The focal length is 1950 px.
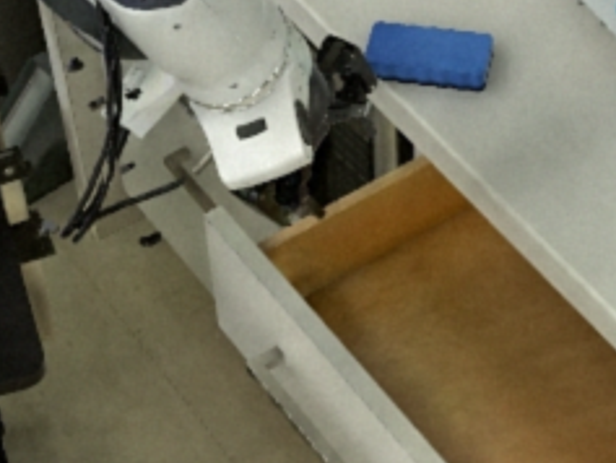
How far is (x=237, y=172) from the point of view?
1.339m

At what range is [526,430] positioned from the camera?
5.521 feet

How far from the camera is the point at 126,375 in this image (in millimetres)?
2600

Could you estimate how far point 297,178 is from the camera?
146.9cm

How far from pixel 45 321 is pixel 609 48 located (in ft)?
1.858

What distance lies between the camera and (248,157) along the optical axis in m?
1.337

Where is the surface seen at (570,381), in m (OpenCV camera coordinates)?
(0.228, 0.130, 1.714)

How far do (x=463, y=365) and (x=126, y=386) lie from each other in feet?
3.093

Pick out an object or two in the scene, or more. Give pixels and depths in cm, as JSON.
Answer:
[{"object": "blue eraser", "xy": [430, 48], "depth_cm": 171.9}]

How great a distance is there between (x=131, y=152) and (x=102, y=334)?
259mm

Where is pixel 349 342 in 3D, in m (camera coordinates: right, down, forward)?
(0.037, 0.099, 1.753)

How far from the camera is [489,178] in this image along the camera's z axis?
164.8 centimetres

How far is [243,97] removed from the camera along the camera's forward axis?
4.356ft

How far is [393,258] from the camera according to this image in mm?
1812
